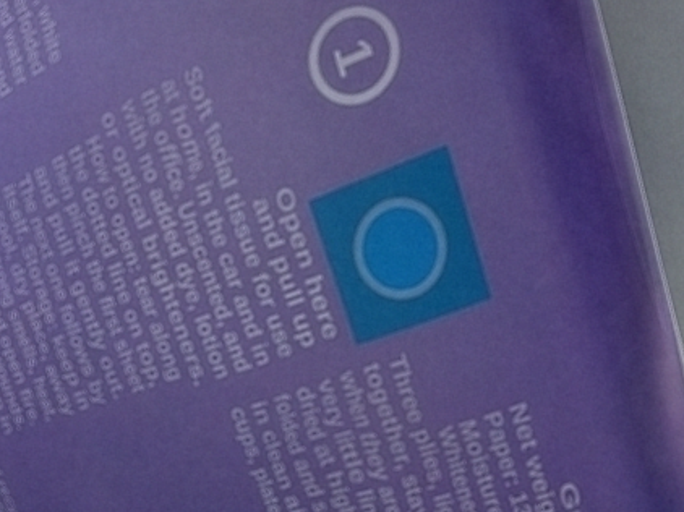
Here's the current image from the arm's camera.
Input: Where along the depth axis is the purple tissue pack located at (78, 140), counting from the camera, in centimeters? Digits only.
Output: 7.1
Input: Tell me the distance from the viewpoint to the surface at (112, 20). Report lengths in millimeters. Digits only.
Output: 68
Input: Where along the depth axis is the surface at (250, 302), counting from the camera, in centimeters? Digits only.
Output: 7.0
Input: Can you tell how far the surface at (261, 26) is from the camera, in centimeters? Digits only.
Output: 6.4
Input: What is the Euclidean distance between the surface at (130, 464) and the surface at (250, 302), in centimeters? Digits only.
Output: 2.3
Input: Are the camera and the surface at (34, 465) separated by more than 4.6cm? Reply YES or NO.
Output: YES
